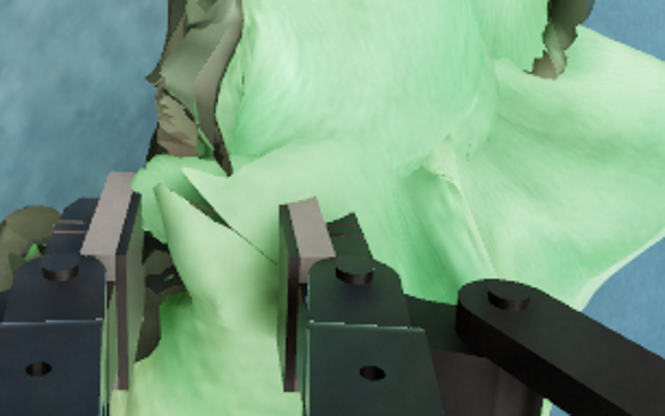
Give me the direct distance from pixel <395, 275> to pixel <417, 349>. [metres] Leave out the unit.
0.027
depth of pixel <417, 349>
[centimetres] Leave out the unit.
9.1
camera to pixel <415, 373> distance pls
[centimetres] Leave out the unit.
8.7
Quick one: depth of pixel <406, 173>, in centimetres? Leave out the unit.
18.3
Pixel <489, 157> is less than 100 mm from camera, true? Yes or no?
No
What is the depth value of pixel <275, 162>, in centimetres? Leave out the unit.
14.3
